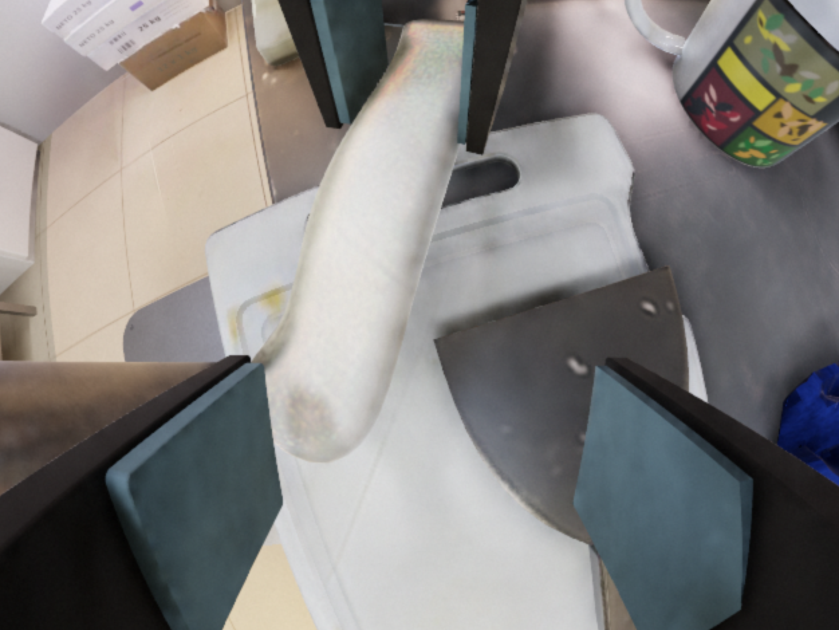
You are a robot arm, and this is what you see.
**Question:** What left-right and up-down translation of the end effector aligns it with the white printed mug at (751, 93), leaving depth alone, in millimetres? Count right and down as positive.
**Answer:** +138, -111

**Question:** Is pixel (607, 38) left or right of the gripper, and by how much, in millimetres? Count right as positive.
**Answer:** +100

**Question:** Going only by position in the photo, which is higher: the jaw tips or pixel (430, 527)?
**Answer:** the jaw tips

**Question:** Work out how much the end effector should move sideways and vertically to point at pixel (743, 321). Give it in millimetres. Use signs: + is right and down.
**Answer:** +152, -8

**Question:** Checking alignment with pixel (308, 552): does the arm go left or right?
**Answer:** left

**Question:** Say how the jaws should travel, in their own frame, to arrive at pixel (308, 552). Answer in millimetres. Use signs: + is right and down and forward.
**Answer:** -52, +97, +74

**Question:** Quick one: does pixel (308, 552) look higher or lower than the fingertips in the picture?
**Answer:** lower

